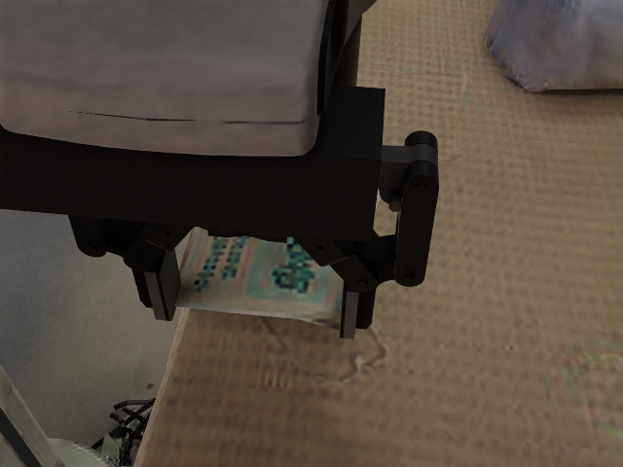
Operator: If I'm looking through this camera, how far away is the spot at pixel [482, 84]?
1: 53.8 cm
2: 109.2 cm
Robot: 1
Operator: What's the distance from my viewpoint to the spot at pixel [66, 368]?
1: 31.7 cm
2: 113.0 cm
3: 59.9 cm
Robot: 2
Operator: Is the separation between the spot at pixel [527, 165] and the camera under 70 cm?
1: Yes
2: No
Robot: 1
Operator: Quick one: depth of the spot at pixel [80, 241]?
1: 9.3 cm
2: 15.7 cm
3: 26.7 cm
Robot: 3
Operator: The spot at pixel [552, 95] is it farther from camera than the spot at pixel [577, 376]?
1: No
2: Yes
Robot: 2
